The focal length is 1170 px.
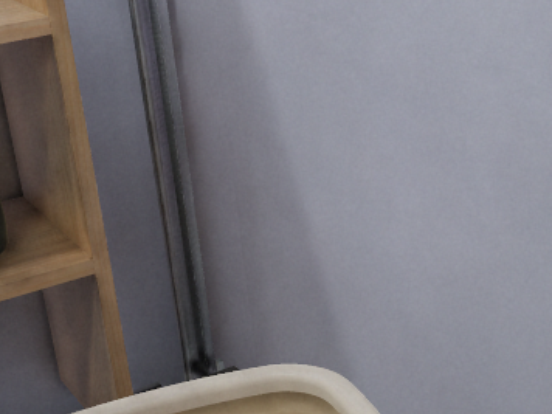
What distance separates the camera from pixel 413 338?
2.962 ft

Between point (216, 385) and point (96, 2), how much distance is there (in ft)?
1.96

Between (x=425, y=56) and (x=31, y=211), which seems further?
(x=31, y=211)

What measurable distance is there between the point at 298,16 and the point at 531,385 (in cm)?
35.4

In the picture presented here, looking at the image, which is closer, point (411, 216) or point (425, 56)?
point (425, 56)

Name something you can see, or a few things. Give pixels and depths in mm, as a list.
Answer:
- wooden shelf (34,64): 1031 mm

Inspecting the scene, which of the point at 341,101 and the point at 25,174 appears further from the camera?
the point at 25,174

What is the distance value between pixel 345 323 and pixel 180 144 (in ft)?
1.01

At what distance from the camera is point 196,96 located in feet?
3.88

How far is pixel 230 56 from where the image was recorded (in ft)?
3.55

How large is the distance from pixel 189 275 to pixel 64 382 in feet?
0.58

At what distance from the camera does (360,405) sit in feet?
2.16

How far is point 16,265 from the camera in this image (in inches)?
40.72

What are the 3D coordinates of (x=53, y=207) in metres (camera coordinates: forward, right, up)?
(1.106, -0.207, 0.000)

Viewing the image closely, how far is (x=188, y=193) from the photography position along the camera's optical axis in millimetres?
1233

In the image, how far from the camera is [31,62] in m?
1.04

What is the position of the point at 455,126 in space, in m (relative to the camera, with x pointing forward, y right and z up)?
(0.777, 0.119, 0.054)

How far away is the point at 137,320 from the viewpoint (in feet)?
4.29
